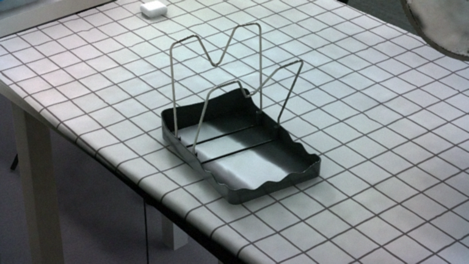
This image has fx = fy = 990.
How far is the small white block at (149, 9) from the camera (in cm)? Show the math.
Actual span ~ 4.2 cm
Edges: (141, 12), (165, 5)
Span in the image = sqrt((165 - 141)**2 + (12 - 5)**2) = 25 px
Depth = focal length * actual span / span in the image = 990 * 4.2 / 25 = 166.3 cm
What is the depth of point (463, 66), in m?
1.54
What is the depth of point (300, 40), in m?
1.61
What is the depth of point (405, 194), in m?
1.24
